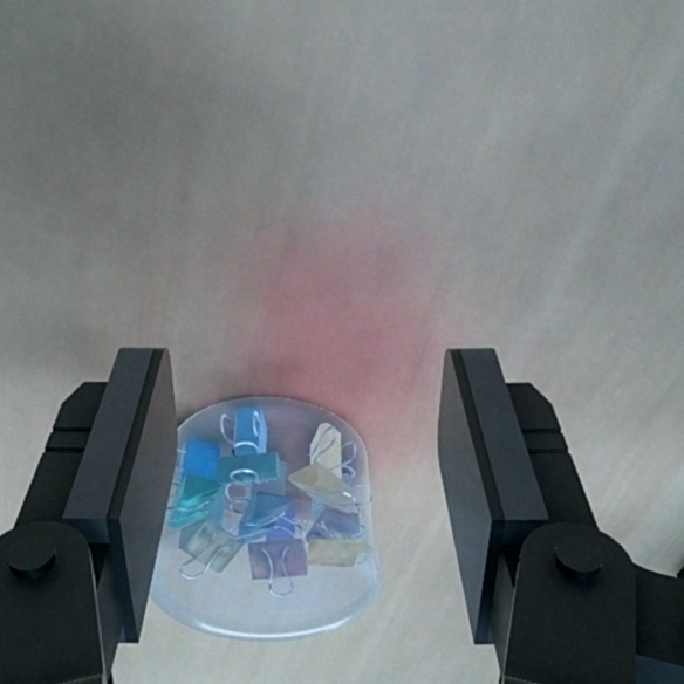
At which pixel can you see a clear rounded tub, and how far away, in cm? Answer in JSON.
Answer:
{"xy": [292, 469], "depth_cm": 37.1}

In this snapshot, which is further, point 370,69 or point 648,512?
point 648,512

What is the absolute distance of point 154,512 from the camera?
0.129 m

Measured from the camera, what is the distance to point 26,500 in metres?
0.115

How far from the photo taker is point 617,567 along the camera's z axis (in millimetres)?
101

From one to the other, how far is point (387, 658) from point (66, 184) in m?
0.367

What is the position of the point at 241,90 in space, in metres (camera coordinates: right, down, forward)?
(-0.032, -0.081, 0.297)

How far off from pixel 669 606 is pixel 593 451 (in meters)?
0.337

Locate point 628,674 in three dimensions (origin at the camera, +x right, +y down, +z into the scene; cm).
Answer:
(2.7, 3.1, 9.1)

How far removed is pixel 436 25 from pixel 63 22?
11.4cm

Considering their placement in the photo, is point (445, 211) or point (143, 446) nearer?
point (143, 446)

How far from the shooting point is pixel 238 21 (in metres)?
0.280

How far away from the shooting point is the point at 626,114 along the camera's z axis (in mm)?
306

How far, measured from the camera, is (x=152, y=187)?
32.3cm

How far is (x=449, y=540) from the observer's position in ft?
1.573

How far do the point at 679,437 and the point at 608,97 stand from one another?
0.607ft

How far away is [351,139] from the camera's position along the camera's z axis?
0.311 metres
